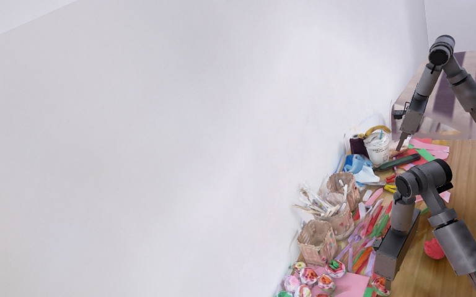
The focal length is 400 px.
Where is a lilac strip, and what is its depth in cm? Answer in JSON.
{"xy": [372, 259], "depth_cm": 114.5}
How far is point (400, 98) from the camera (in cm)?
211.5
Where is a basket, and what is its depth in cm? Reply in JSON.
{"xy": [314, 237], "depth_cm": 126.0}
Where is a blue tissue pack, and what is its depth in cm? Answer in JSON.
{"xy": [353, 167], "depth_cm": 146.6}
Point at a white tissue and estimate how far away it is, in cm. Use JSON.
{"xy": [367, 175], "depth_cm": 142.8}
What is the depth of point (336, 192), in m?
1.309
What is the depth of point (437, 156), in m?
1.423
